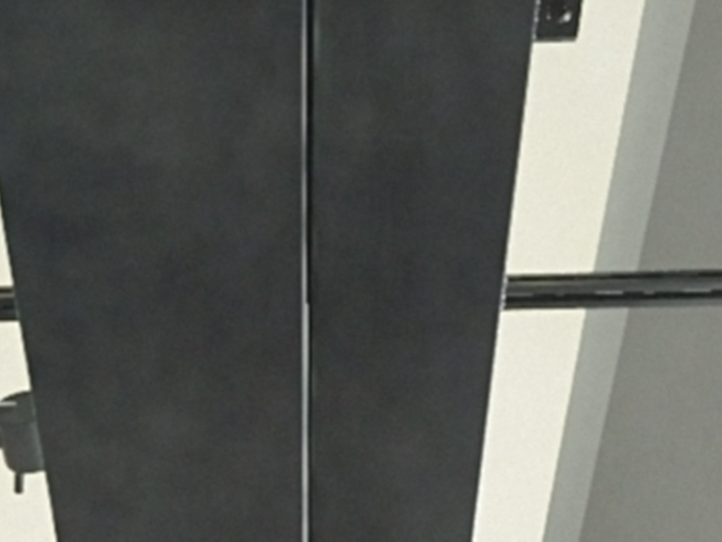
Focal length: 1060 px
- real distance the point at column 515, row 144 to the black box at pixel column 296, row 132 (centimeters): 2
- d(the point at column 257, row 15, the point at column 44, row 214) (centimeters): 3
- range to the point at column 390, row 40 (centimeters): 10
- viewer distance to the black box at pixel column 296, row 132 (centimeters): 10
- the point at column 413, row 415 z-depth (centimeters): 12
